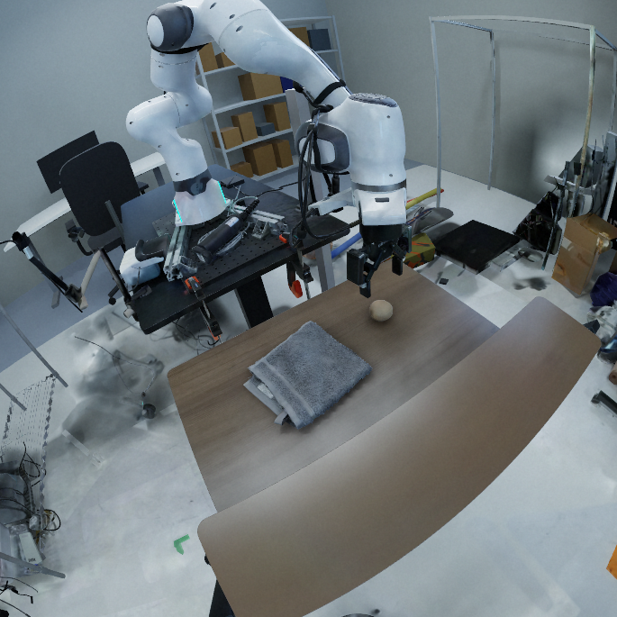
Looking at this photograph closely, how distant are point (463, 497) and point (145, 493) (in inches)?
51.89

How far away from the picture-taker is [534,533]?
768 millimetres

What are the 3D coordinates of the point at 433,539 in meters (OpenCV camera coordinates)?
(0.423, 0.766, 0.860)

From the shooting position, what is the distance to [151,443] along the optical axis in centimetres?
130.4

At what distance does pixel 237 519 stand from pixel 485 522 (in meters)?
1.014

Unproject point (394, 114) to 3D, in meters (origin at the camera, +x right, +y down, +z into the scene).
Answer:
(0.120, -0.266, 0.392)

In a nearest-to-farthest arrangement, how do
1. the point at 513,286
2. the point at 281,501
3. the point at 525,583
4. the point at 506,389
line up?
the point at 281,501, the point at 506,389, the point at 525,583, the point at 513,286

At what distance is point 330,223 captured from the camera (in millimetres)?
897

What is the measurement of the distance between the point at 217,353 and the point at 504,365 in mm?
545

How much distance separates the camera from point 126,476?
3.869ft

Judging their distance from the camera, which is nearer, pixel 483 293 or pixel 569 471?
pixel 569 471

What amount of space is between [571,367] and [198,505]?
4.140 ft

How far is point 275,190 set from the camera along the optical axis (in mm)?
1164

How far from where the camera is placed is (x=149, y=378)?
1.606 meters

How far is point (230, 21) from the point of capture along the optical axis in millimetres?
379

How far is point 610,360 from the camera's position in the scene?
117.2 cm

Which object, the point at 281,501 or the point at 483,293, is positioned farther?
the point at 483,293
